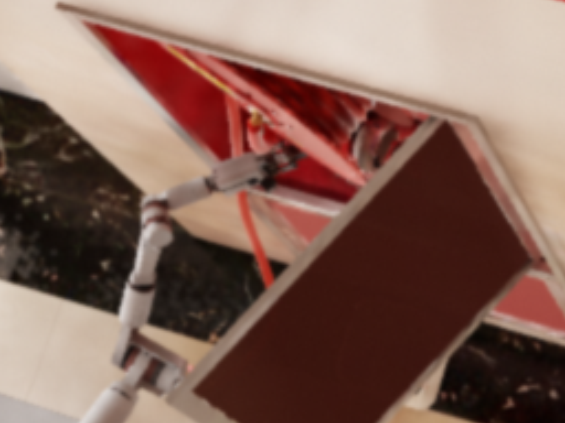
Q1. what depth is the fire hose cabinet at (208, 109) at
A rough figure will do.
A1. 5.1 m

Q2. Which is closer to the camera if you compare the spot at (281, 117) and the red hose at (241, 194)?
A2. The spot at (281, 117)

Q3. What's the distance from my viewpoint to the spot at (197, 124)? A rough figure will do.
A3. 5.1 m

Q4. i need the depth for the spot at (312, 122)
A rough figure will do.
A4. 4.4 m

Q5. Which would the camera see as farther away: the spot at (334, 234) or the spot at (416, 404)?
A5. The spot at (416, 404)

Q6. The spot at (73, 9) is less than 6.5 m from camera, true? Reply YES or NO.
A6. YES

